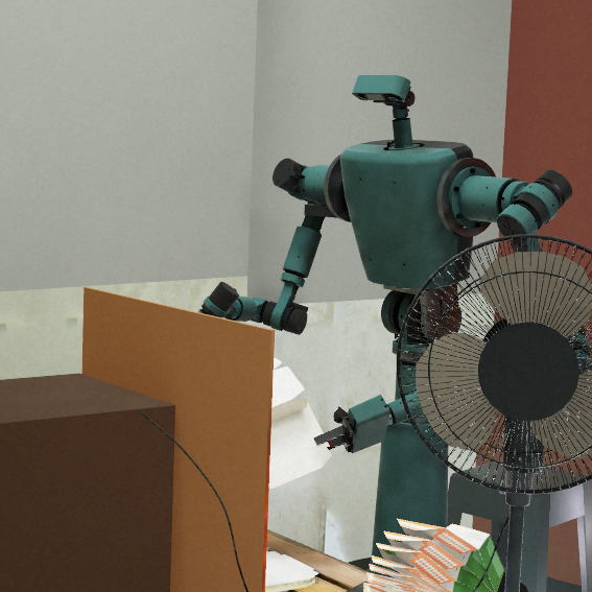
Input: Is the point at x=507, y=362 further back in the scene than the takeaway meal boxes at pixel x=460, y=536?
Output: No
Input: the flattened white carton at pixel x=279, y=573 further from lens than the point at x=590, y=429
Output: Yes
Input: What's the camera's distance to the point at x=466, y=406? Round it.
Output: 2.2 m
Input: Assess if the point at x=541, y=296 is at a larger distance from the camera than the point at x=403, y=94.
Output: No
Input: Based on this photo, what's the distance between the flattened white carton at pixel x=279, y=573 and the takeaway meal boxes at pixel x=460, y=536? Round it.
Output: 0.4 m
